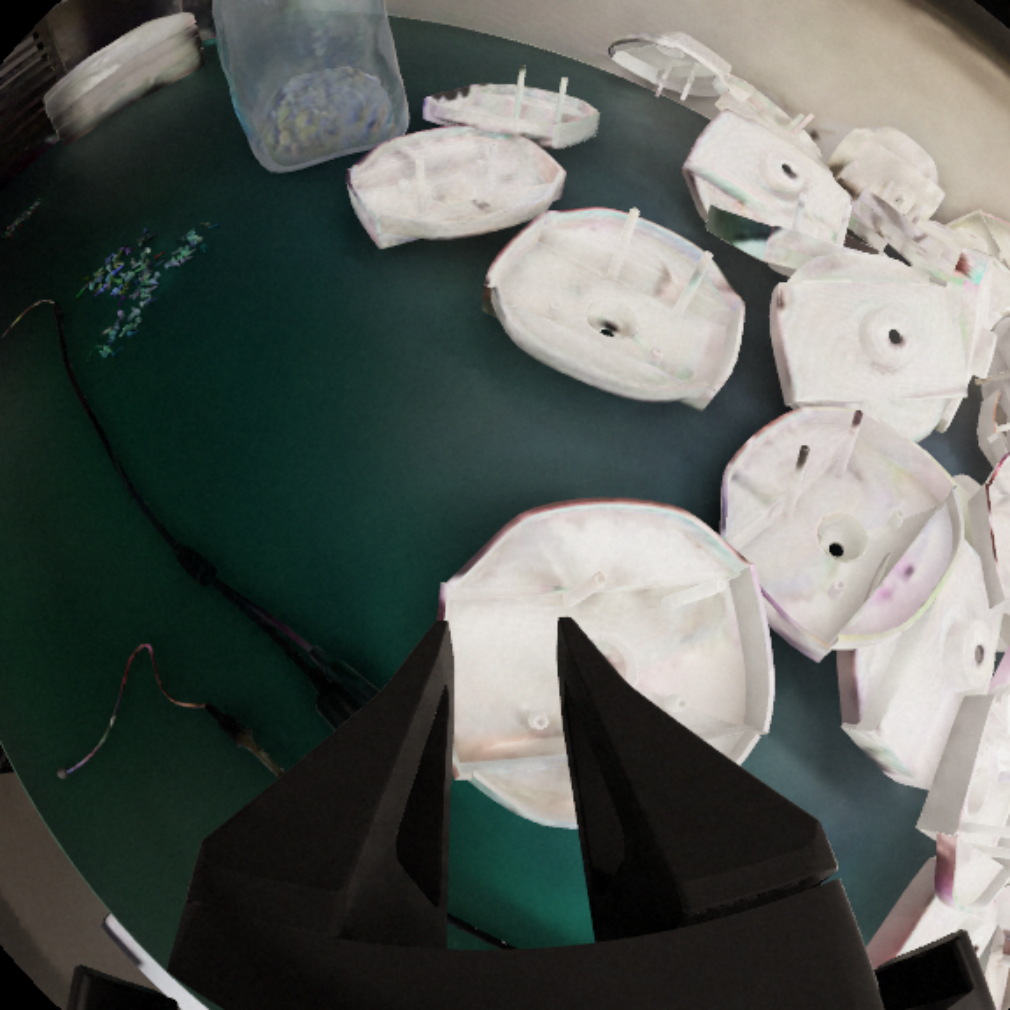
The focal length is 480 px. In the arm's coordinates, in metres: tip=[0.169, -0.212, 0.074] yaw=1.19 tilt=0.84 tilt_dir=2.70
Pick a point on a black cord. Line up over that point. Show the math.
Black cord: pixel (342, 702)
Where the gripper would land: (496, 644)
Offset right in the picture ~ -0.052 m
Offset up in the picture ~ -0.020 m
Picture right, in the arm's axes = (cos(yaw), sin(yaw)) = (cos(1.19), sin(1.19)) = (0.372, 0.928)
Picture up, in the arm's axes = (-sin(yaw), cos(yaw)) = (-0.928, 0.372)
Move = offset right * picture right + offset up * picture up = -0.052 * (0.372, 0.928) + (-0.020) * (-0.928, 0.372) = (-0.001, -0.056) m
Target = tip + move = (0.169, -0.212) + (-0.001, -0.056) = (0.168, -0.268) m
Length of the move = sqrt((-0.001)**2 + (-0.056)**2) = 0.056 m
Lined up to begin with (within 0.02 m)? 0.056 >= 0.02, so no
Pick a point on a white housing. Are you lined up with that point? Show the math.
White housing: pixel (539, 304)
Where the gripper would land: (496, 644)
Offset right in the picture ~ 0.021 m
Offset up in the picture ~ 0.143 m
Picture right, in the arm's axes = (cos(yaw), sin(yaw)) = (cos(1.19), sin(1.19)) = (0.372, 0.928)
Picture up, in the arm's axes = (-sin(yaw), cos(yaw)) = (-0.928, 0.372)
Move = offset right * picture right + offset up * picture up = 0.021 * (0.372, 0.928) + 0.143 * (-0.928, 0.372) = (-0.125, 0.073) m
Target = tip + move = (0.169, -0.212) + (-0.125, 0.073) = (0.044, -0.139) m
Length of the move = sqrt((-0.125)**2 + 0.073**2) = 0.145 m
Lined up (within 0.02 m)? 0.145 >= 0.02, so no
